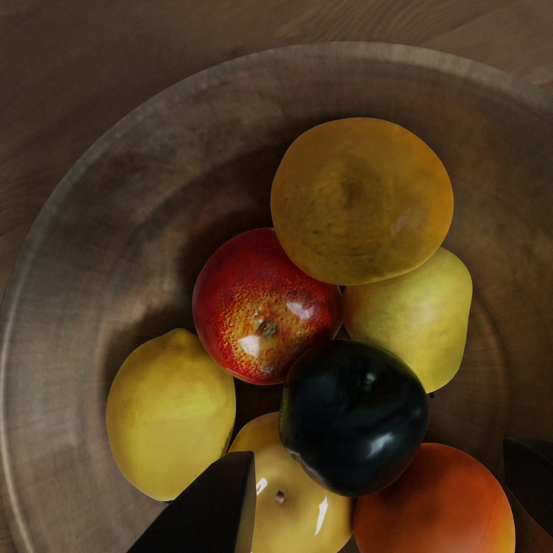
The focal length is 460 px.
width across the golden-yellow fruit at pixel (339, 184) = 7 centimeters
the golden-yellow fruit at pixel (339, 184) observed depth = 18 centimeters
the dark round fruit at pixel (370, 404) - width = 6 centimeters
